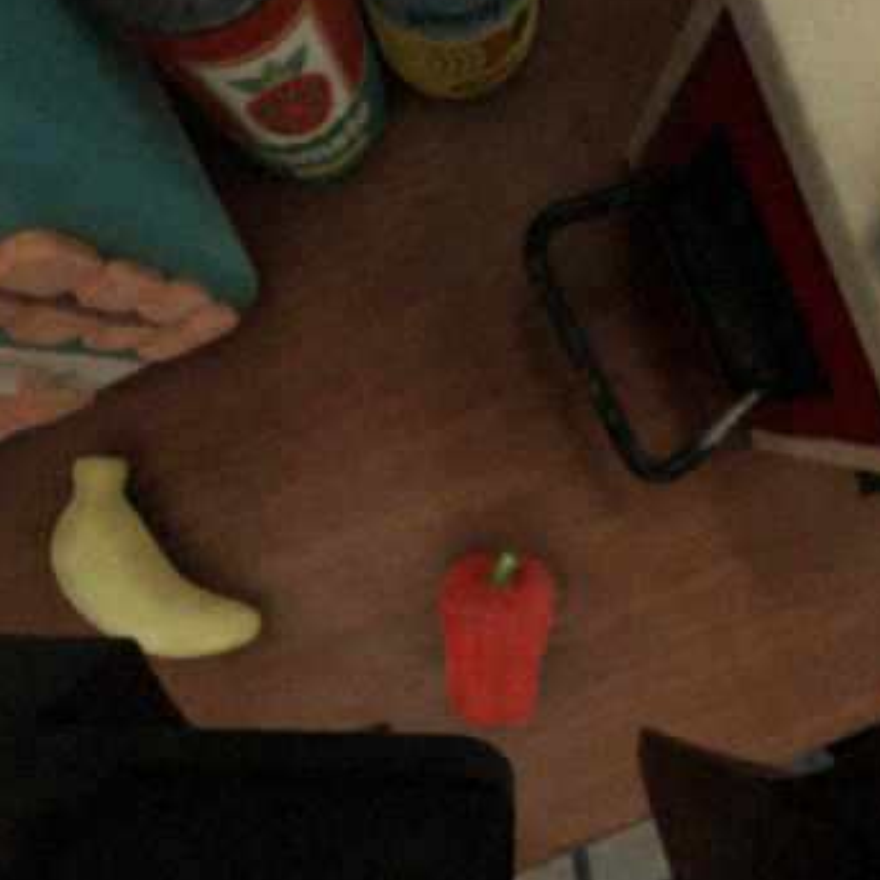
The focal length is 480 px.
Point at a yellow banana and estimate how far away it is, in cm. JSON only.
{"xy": [116, 566], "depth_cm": 18.2}
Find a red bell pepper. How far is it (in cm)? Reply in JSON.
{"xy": [474, 620], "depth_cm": 16.7}
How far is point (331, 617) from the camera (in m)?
0.21
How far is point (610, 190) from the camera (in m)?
0.15
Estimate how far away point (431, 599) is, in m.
0.21
